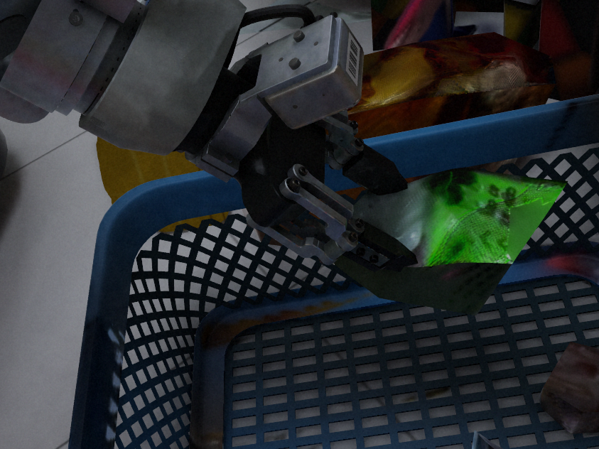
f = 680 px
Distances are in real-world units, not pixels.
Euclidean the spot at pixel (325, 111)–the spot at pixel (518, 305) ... 13.3 inches
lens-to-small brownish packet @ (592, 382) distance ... 19.6 inches
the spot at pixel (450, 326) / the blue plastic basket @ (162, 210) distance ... 10.4 inches
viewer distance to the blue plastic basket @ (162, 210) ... 22.5 inches
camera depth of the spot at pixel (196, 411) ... 22.5 inches
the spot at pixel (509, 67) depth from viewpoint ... 24.5 inches
